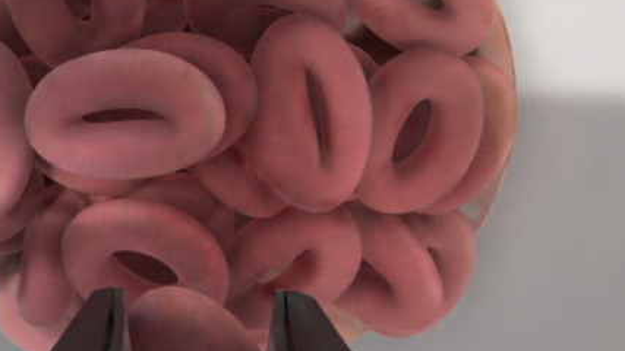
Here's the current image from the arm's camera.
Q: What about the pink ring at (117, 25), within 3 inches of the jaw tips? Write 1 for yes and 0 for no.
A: 1
